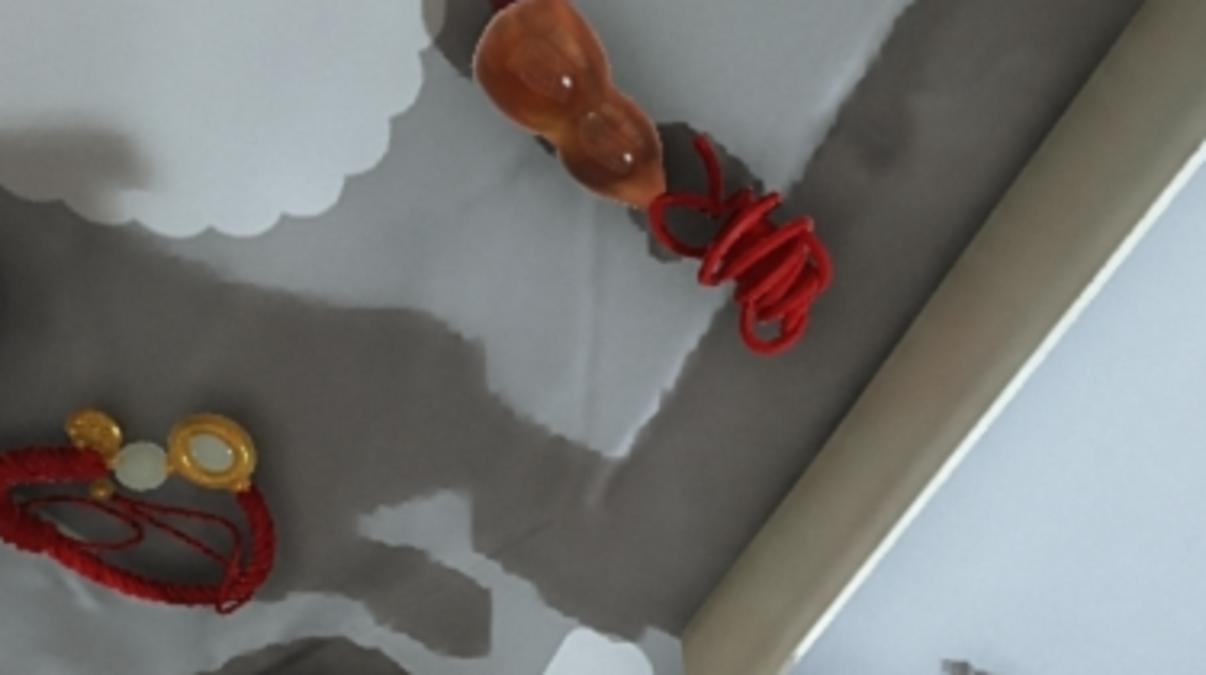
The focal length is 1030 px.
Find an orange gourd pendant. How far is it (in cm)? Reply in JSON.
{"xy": [750, 245], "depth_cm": 15.2}
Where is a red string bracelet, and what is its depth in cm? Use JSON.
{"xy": [210, 464], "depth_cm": 17.7}
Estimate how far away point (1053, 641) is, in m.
0.208
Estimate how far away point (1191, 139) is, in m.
0.127
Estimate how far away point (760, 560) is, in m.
0.189
